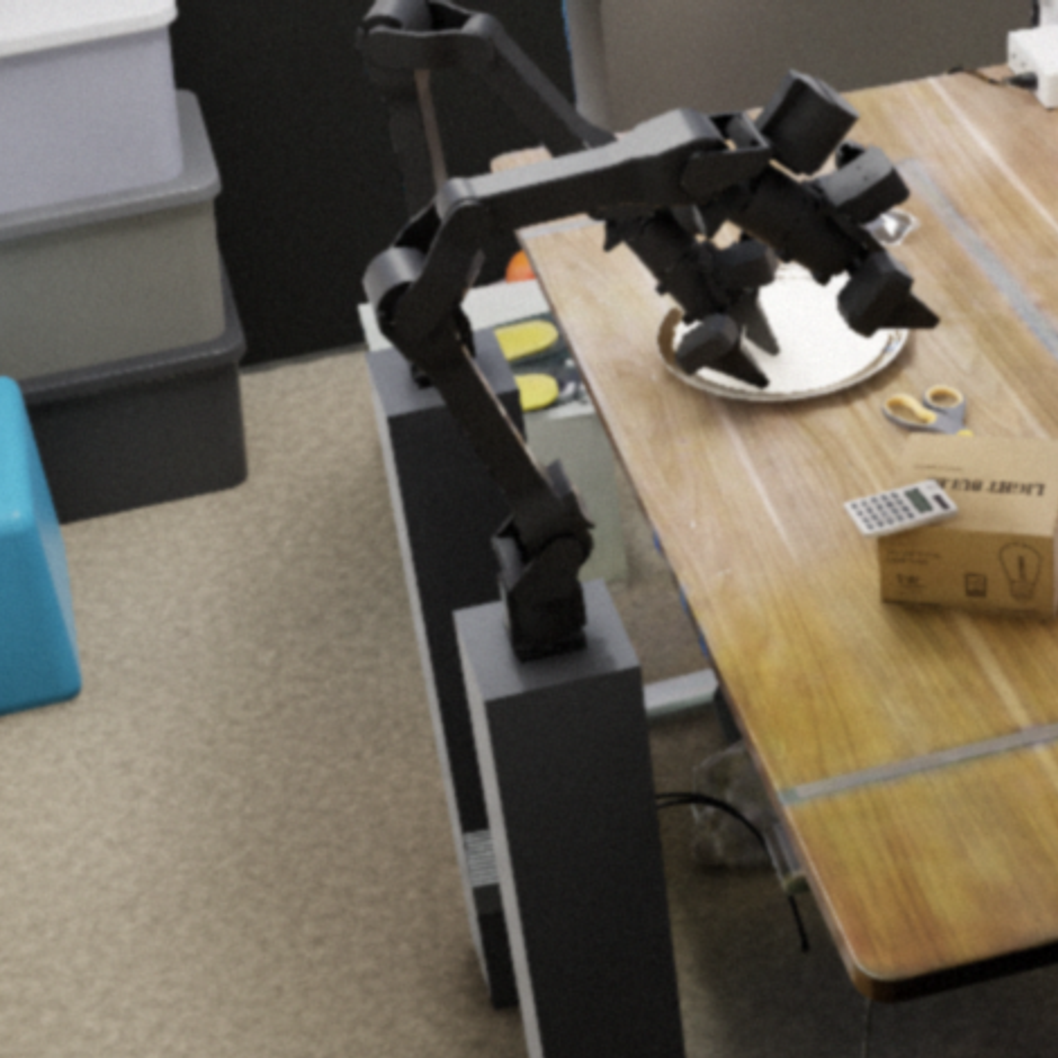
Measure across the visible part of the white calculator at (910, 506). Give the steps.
Actual size ~ 8.7 cm
Opposite edges: (853, 522), (947, 496)
Size in the image = sqrt((947 - 853)**2 + (522 - 496)**2) = 98 px
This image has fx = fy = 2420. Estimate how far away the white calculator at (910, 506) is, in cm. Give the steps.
Depth = focal length * actual size / size in the image = 2420 * 8.7 / 98 = 214.8 cm
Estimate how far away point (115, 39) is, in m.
3.50
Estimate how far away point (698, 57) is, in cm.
421.3
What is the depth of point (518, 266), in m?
4.17
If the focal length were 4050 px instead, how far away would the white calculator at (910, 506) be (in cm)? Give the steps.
Depth = focal length * actual size / size in the image = 4050 * 8.7 / 98 = 359.5 cm
